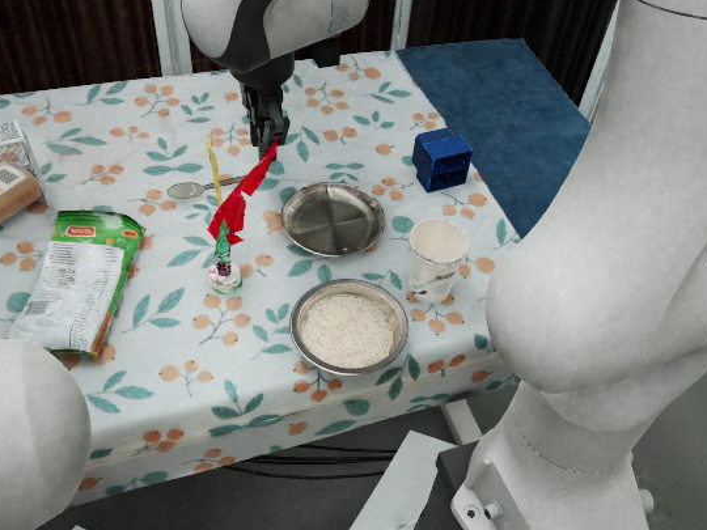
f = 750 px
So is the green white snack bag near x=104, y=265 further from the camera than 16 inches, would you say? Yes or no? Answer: Yes.
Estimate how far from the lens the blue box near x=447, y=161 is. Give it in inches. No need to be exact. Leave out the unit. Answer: 41
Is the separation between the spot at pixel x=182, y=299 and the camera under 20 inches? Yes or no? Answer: No.
